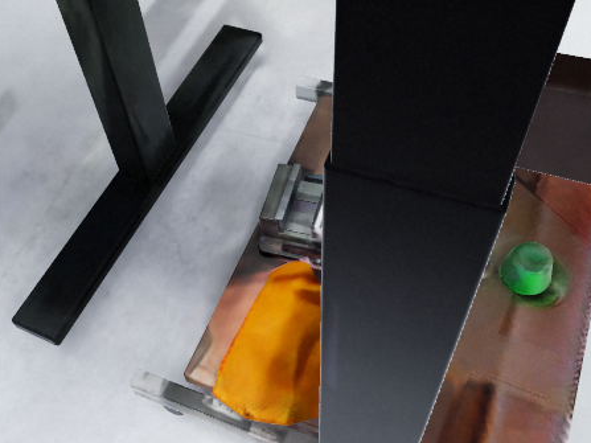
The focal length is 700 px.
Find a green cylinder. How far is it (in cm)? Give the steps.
Location: (526, 273)
Opposite edges: (498, 268), (552, 268)
Apparent size = 552 - 498 = 54 px
Physical size ≈ 5.8 cm
Distance from the camera = focal length · physical size / apparent size = 700 · 5.8 / 54 = 75.2 cm
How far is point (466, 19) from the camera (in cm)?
24.7
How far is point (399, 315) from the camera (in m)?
0.421
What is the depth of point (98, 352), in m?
0.896
